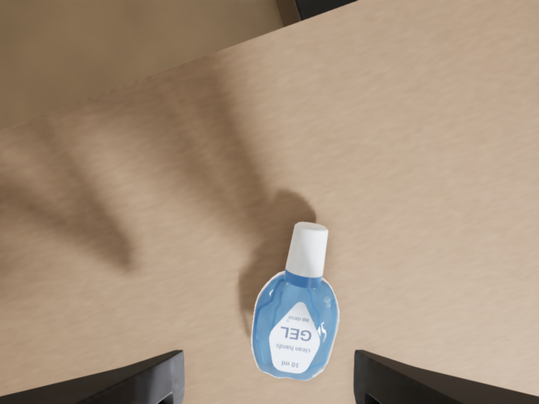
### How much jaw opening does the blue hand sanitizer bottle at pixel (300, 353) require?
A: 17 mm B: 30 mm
B: 30 mm

